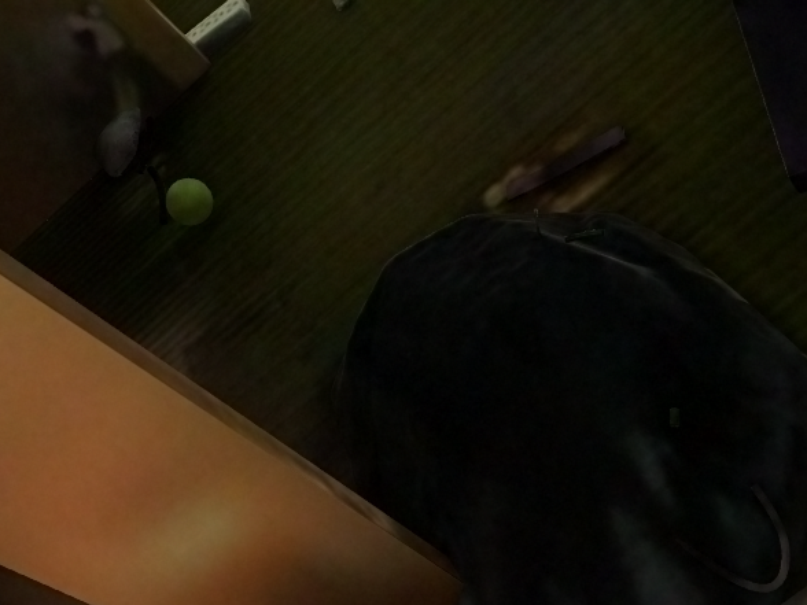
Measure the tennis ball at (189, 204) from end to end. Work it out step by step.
Actual size ≈ 6.6 cm
Edge pixels: (189, 178), (189, 226)
Size in pixels = 226 − 178 = 48 px
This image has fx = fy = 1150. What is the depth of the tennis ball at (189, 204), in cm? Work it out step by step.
Distance = focal length × actual size / size in pixels = 1150 × 6.6 / 48 = 158.1 cm
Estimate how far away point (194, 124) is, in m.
1.78
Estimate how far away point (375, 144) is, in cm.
148.9
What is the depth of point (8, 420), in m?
0.72
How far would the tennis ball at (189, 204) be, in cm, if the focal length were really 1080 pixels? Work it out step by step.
Distance = focal length × actual size / size in pixels = 1080 × 6.6 / 48 = 148.5 cm
